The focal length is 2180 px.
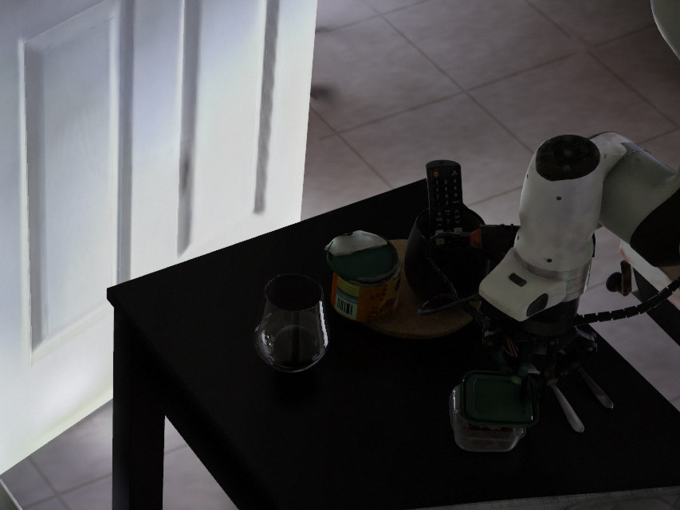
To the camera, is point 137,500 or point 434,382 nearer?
point 434,382

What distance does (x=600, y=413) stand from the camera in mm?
2609

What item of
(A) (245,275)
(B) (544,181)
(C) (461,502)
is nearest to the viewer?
(B) (544,181)

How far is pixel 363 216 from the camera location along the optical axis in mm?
2870

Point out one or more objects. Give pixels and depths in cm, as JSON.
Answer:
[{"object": "plastic container", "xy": [493, 445], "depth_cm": 253.2}, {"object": "black remote control", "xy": [449, 189], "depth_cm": 268.0}, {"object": "silver fork", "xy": [574, 421], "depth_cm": 258.8}, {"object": "clear glass cup", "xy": [281, 341], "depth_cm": 257.2}, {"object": "round container", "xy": [381, 296], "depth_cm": 266.9}, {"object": "round green lid", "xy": [370, 259], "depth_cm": 268.7}]

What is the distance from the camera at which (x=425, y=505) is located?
247.2 centimetres

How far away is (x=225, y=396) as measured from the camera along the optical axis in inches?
101.89

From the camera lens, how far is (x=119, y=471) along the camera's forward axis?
289.1 centimetres

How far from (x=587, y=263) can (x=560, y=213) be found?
9.6cm

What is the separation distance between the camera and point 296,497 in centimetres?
246.8

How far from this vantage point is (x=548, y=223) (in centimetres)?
234.5

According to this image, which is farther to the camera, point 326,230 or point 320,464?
point 326,230

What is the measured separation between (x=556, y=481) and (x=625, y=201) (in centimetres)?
35.9

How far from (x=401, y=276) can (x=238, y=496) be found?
380 mm

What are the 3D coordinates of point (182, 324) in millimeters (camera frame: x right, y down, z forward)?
(-194, 86, 2681)

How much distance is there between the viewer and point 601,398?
8.607 ft

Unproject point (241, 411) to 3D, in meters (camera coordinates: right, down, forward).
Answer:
(-0.115, 0.184, 2.570)

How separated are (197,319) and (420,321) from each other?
27.6 centimetres
